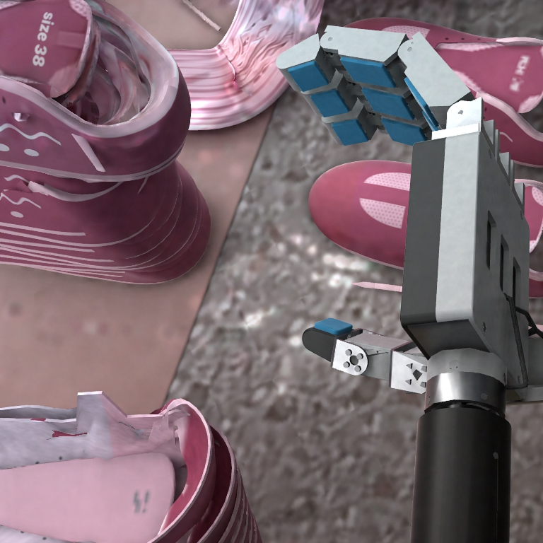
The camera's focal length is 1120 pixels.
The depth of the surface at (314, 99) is 718 millimeters.
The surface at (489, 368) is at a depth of 563 millimeters.
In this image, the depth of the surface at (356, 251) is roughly 1140 millimeters.
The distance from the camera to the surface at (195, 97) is 1167 millimeters.
